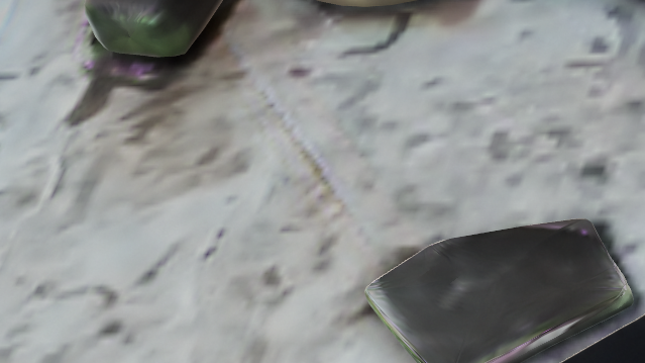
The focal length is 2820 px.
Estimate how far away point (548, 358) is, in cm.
52.8
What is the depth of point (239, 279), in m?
0.571
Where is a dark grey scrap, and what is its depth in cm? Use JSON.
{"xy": [504, 281], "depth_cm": 53.9}
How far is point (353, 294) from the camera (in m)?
0.557
